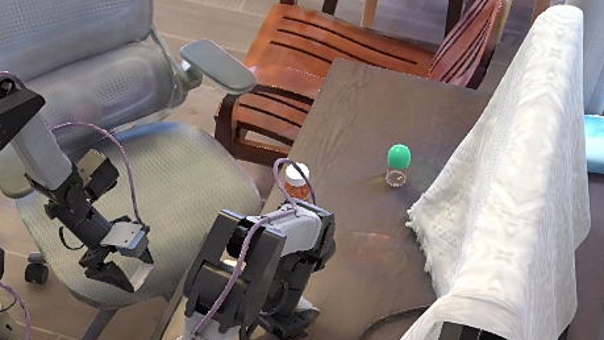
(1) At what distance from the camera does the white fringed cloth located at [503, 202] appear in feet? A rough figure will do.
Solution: 4
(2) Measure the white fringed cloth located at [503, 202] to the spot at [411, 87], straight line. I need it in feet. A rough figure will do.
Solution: 3
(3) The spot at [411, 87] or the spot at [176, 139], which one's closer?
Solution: spot at [411, 87]
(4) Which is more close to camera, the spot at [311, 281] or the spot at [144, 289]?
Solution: spot at [311, 281]
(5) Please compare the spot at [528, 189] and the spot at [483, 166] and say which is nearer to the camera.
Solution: spot at [528, 189]
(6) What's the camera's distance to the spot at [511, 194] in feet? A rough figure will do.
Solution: 4
